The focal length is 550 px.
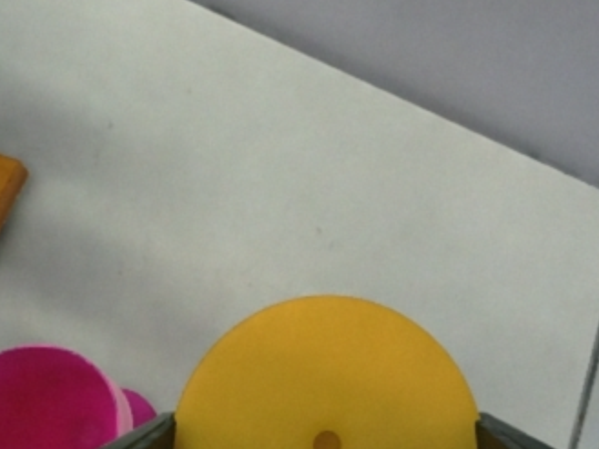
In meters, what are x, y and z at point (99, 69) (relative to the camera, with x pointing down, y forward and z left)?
(-0.138, 0.546, 0.181)

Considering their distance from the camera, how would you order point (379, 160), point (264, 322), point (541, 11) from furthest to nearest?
1. point (379, 160)
2. point (541, 11)
3. point (264, 322)

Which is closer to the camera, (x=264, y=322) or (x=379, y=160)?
(x=264, y=322)

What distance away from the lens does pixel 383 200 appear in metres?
0.52

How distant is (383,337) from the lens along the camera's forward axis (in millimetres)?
138

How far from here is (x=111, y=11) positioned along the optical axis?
0.57 m

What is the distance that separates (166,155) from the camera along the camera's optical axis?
0.52 m

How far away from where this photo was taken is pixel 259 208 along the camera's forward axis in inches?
19.92

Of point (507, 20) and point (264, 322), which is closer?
point (264, 322)

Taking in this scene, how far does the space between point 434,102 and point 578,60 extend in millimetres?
147

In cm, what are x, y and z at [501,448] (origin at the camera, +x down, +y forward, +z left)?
(4.7, 10.8, -4.2)

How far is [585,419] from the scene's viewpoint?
1.546ft

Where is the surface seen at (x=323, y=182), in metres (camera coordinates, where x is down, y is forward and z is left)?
(-0.036, 0.522, -0.024)

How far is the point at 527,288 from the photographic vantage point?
499 millimetres

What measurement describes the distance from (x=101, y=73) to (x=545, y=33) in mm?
388

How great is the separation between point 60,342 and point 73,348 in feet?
0.04

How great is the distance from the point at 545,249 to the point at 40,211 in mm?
454

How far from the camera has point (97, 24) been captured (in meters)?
0.56

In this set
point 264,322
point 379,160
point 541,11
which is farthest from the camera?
point 379,160

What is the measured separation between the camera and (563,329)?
0.49 metres

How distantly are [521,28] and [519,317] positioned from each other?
24.4 cm

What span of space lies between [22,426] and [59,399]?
0.081 feet
